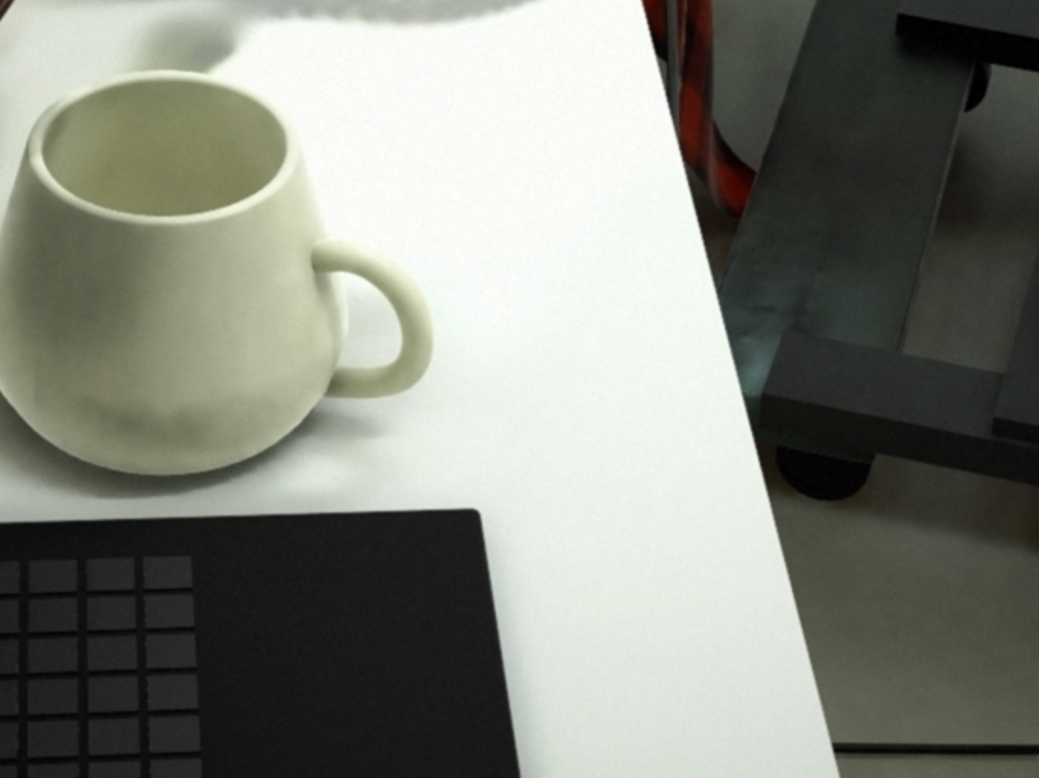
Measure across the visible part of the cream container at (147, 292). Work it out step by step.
Actual size ≈ 13.6 cm
Opposite edges: (101, 79), (257, 453)
Size in the image = √((257 - 101)² + (453 - 79)²) = 405 px
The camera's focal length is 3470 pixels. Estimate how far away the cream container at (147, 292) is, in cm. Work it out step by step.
Distance = focal length × actual size / size in the image = 3470 × 13.6 / 405 = 116.5 cm
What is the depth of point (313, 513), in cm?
112.2
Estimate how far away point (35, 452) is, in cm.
115.7
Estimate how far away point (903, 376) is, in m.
2.267
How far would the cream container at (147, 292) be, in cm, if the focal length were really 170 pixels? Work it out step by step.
Distance = focal length × actual size / size in the image = 170 × 13.6 / 405 = 5.7 cm
